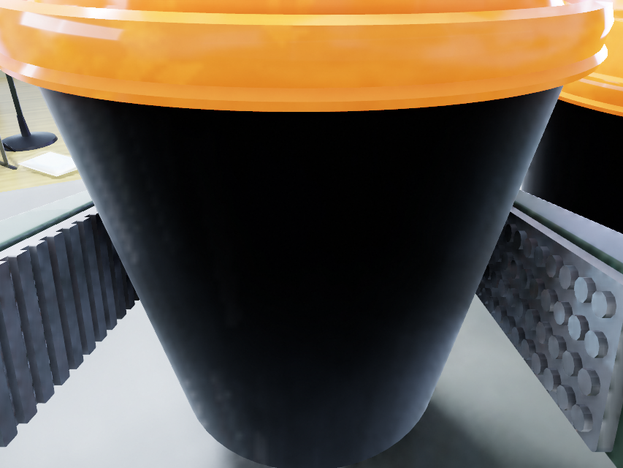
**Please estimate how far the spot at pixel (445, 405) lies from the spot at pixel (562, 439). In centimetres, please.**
3.1 cm

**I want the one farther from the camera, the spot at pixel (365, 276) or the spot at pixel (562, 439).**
the spot at pixel (562, 439)

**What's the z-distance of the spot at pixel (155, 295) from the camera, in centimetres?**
7.5 cm

